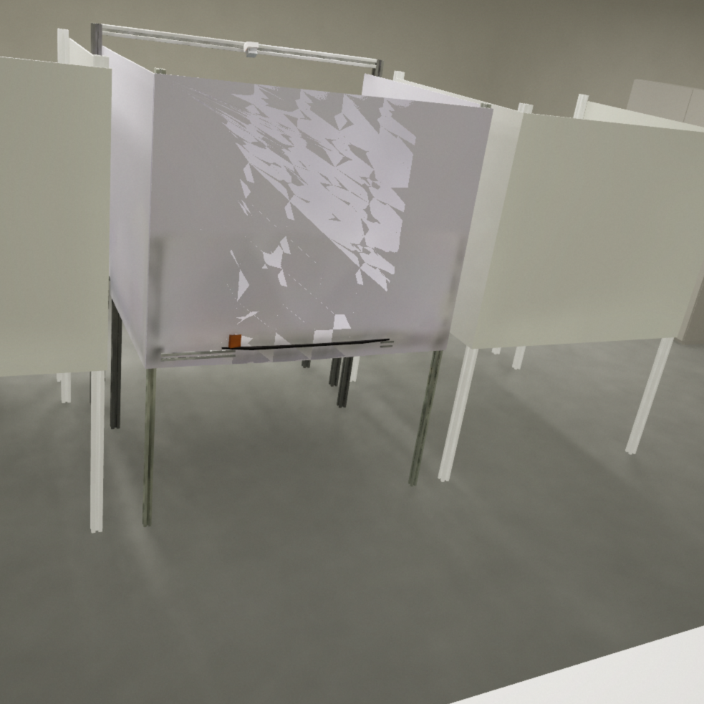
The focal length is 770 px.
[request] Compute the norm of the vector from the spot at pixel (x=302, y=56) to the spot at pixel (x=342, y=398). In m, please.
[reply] 1.7
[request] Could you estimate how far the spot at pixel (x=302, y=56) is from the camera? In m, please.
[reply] 3.5
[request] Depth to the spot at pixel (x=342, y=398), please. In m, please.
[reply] 4.1
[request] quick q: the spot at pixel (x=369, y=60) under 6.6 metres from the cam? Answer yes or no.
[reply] Yes
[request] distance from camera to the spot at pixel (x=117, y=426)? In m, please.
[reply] 3.6
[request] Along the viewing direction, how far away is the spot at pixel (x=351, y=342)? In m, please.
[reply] 3.0
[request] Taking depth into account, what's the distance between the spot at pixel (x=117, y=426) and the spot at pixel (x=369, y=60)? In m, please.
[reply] 2.1
